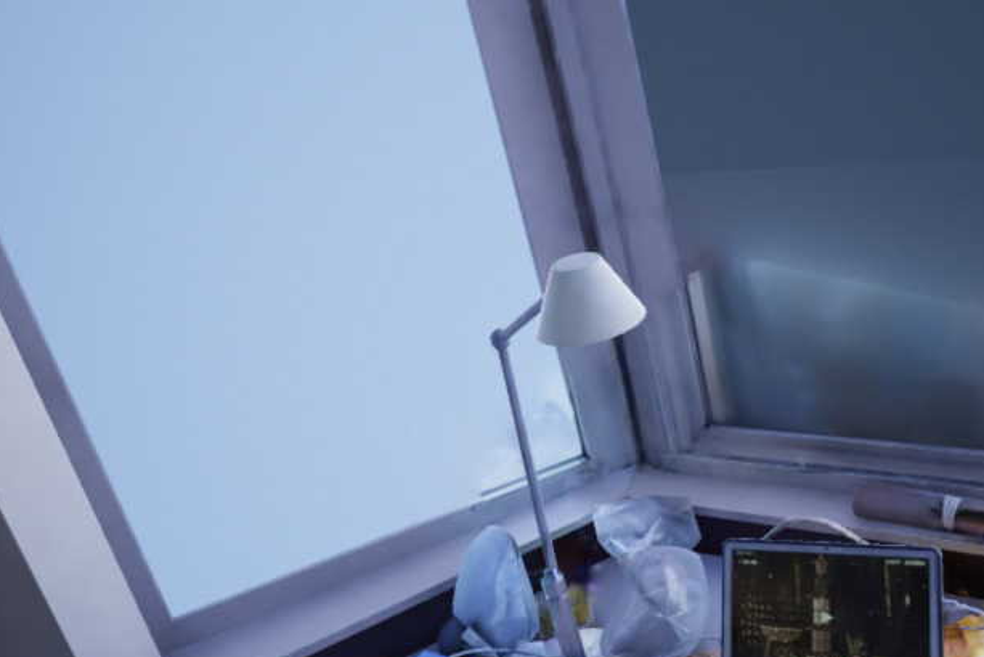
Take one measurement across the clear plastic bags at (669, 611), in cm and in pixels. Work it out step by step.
True span ≈ 11.7 cm
Edges: (621, 594), (705, 624)
Span in the image = sqrt((705 - 621)^2 + (624 - 594)^2) = 89 px
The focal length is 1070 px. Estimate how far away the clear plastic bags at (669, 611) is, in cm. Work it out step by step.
Depth = focal length * true span / span in the image = 1070 * 11.7 / 89 = 140.7 cm
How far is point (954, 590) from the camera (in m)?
1.44
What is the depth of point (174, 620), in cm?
154.1
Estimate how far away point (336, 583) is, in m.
1.61
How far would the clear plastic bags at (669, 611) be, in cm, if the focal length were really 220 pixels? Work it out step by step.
Depth = focal length * true span / span in the image = 220 * 11.7 / 89 = 28.9 cm
